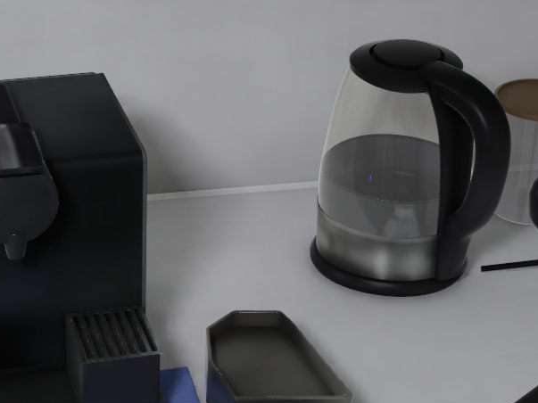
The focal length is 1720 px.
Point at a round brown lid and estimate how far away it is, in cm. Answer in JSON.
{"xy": [512, 99], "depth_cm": 189.8}
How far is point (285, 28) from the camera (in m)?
1.905
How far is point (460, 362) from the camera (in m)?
1.686
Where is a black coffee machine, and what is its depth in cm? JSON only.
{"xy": [70, 143], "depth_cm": 154.9}
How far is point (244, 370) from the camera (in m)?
1.594
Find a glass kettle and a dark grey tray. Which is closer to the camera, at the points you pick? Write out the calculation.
Glass kettle: pixel (368, 211), depth ~ 175.3 cm
Dark grey tray: pixel (263, 382), depth ~ 157.6 cm
Depths: 157.6 < 175.3
Closer: dark grey tray
